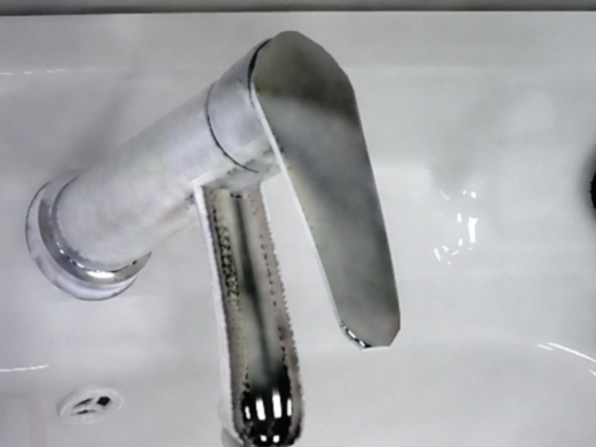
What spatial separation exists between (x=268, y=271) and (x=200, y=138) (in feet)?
0.184

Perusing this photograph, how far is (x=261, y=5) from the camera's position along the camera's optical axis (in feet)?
3.522

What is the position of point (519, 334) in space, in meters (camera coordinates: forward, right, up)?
(1.156, 0.099, -0.049)

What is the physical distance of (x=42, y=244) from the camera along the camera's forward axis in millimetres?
1046

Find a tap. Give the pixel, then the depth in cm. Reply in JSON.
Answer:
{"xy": [303, 116], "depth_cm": 89.9}

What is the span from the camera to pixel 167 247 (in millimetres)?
1084

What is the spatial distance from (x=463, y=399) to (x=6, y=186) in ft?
0.806

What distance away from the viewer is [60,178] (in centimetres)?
105.9

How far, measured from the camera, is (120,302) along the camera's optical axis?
106.8cm

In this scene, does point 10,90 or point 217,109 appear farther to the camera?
point 10,90

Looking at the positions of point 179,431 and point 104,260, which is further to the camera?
point 179,431

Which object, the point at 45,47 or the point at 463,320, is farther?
the point at 463,320

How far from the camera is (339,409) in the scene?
115.7 centimetres

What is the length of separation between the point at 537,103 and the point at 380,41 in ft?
0.287

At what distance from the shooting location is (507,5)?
113.5 cm

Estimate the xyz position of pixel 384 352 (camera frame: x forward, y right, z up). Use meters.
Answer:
(1.126, 0.038, -0.056)

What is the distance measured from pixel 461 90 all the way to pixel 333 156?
0.215 metres

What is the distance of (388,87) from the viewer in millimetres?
1084
